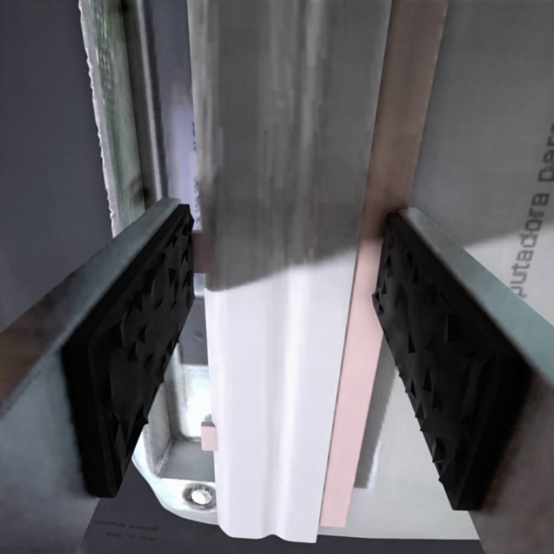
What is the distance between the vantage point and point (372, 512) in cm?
15.9

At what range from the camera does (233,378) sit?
0.361 feet

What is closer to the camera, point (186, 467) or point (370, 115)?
point (370, 115)

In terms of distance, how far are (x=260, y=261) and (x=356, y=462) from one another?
7.1cm

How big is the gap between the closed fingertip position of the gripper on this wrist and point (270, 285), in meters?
0.008

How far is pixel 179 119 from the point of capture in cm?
12.6

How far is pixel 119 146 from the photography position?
0.386ft

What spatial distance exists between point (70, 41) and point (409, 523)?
197mm

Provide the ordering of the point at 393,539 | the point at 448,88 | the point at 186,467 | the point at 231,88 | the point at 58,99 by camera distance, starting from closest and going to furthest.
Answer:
the point at 231,88 < the point at 448,88 < the point at 58,99 < the point at 186,467 < the point at 393,539

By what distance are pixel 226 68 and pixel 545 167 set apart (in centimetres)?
8.2

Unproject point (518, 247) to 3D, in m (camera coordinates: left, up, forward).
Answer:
(-0.064, 0.008, 0.116)

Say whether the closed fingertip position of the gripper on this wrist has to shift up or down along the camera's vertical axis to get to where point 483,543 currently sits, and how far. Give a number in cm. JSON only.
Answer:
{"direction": "down", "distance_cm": 3.4}

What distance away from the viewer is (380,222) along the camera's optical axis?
89 millimetres

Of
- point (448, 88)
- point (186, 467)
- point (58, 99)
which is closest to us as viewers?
point (448, 88)

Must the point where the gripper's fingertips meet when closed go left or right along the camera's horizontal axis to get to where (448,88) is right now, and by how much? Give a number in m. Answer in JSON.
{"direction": "right", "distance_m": 0.037}

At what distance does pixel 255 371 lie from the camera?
108mm

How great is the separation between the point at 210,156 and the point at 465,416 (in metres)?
0.061

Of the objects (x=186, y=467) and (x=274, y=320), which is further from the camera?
(x=186, y=467)

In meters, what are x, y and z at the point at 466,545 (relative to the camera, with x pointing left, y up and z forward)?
(-0.089, -0.127, 0.206)

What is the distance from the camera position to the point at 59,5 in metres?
0.125

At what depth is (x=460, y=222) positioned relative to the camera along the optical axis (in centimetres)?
11.3

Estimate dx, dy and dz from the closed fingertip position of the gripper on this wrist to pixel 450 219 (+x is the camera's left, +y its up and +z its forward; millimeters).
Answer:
(-43, 11, 19)

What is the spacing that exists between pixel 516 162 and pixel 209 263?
78 millimetres

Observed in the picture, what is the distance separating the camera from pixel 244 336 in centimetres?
10.3

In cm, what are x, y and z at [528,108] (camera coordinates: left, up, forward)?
(-5.8, 3.9, 10.2)

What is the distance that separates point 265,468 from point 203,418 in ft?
0.171
